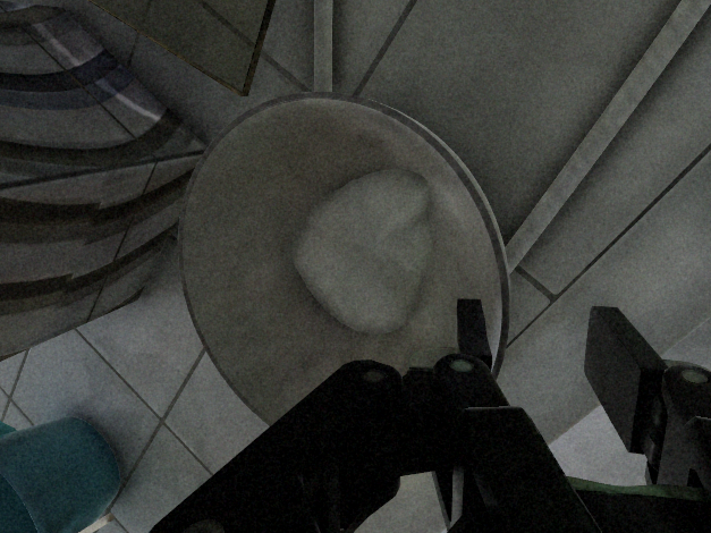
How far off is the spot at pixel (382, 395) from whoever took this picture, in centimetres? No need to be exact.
11 centimetres
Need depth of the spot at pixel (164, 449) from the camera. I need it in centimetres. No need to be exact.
36 centimetres
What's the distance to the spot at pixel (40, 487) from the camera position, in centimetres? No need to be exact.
33 centimetres
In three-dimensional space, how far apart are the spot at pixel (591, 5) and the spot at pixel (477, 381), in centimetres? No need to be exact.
14 centimetres
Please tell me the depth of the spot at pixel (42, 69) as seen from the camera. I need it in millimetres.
238 millimetres
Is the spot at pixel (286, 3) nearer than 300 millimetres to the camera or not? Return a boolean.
true
